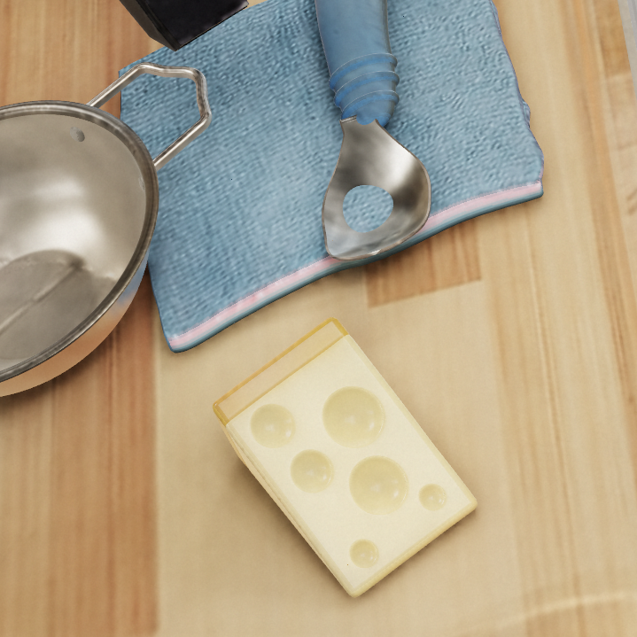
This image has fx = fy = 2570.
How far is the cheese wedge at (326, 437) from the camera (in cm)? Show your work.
True span: about 5.7 cm
Edges: (268, 361), (415, 553)
Span in pixels = sqrt((415 - 268)^2 + (553 - 361)^2) = 242 px
Depth = focal length * true span / span in pixels = 2570 * 5.7 / 242 = 60.5 cm
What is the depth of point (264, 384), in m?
0.61
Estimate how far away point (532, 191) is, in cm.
65.3
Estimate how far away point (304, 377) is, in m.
0.61
